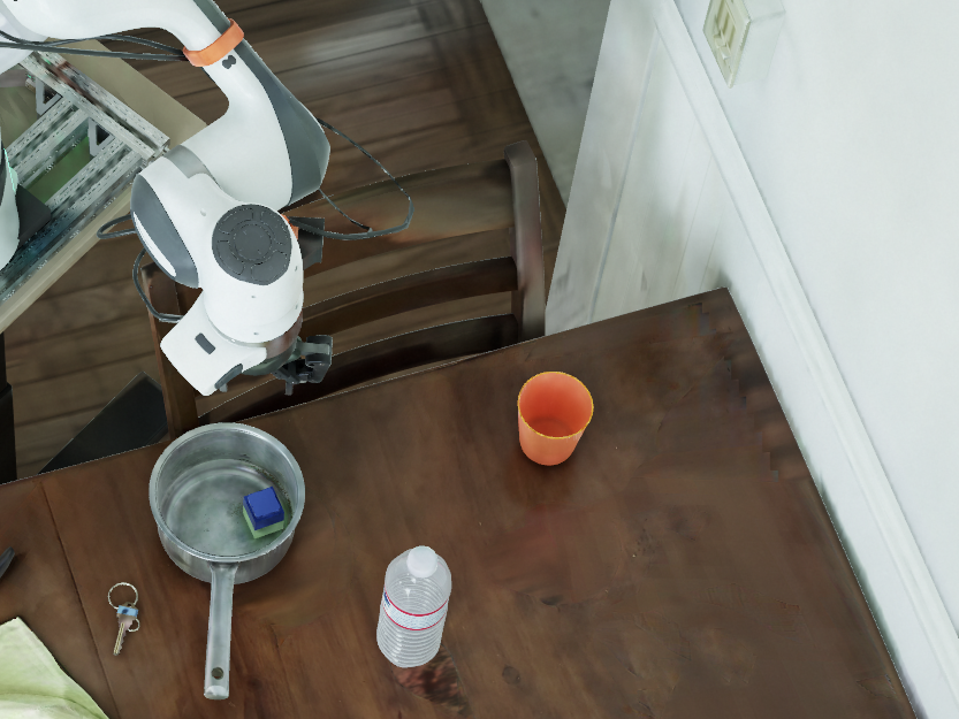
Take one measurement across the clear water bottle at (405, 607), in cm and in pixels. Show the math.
True size ≈ 6.5 cm
Edge pixels: (381, 603), (446, 615)
Size in the image = sqrt((446 - 381)^2 + (615 - 603)^2) = 66 px
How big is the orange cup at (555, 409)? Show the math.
True size ≈ 9.9 cm
Edge pixels: (555, 371), (555, 464)
Size in the image = 464 - 371 = 93 px
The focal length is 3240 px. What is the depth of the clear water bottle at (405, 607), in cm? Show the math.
Distance from the camera = focal length * true size / size in the image = 3240 * 6.5 / 66 = 319.1 cm
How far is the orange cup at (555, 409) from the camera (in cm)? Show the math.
Distance from the camera = focal length * true size / size in the image = 3240 * 9.9 / 93 = 344.9 cm
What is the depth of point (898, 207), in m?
2.974
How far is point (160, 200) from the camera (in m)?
2.797
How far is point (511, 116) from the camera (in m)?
4.454
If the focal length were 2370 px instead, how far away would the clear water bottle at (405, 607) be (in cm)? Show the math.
Distance from the camera = focal length * true size / size in the image = 2370 * 6.5 / 66 = 233.4 cm
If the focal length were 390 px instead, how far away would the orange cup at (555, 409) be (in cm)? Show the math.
Distance from the camera = focal length * true size / size in the image = 390 * 9.9 / 93 = 41.5 cm
